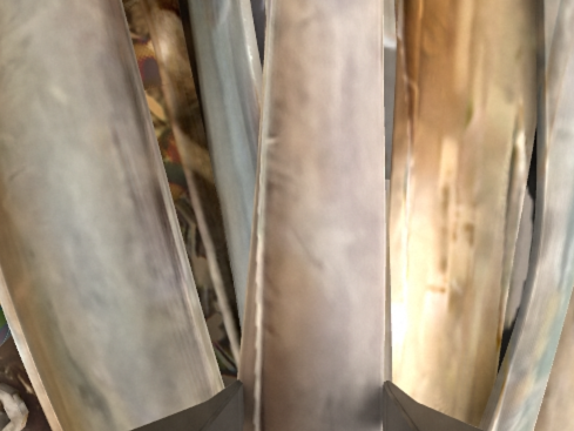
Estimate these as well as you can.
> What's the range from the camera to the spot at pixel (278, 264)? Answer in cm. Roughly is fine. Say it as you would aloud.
eighteen centimetres
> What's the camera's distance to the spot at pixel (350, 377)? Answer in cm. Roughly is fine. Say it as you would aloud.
eighteen centimetres
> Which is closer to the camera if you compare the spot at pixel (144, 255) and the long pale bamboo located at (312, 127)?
the long pale bamboo located at (312, 127)
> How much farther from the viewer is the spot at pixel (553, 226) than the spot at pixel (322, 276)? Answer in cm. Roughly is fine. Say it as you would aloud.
eight centimetres
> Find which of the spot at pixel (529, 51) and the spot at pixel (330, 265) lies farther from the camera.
the spot at pixel (529, 51)
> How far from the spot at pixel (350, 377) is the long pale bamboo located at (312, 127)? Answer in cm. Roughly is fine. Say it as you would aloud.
eight centimetres
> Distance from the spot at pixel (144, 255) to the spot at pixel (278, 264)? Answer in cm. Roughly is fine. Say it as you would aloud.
ten centimetres
